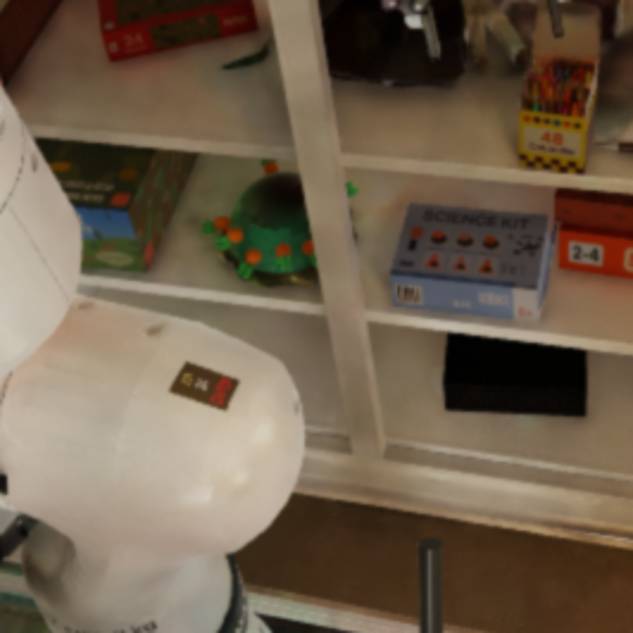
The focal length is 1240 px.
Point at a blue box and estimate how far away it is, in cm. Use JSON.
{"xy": [472, 272], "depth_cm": 159.2}
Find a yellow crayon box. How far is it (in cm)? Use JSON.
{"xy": [560, 77], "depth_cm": 135.0}
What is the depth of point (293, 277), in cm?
168.2
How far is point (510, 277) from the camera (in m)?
1.579
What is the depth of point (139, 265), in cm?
173.5
